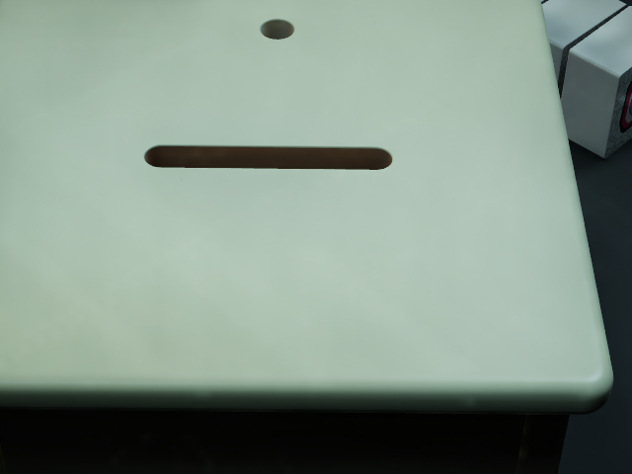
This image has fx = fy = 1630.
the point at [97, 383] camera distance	34.3cm
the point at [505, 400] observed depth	34.6cm
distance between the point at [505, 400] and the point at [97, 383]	8.6cm
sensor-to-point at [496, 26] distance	43.9cm
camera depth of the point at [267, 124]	40.6cm
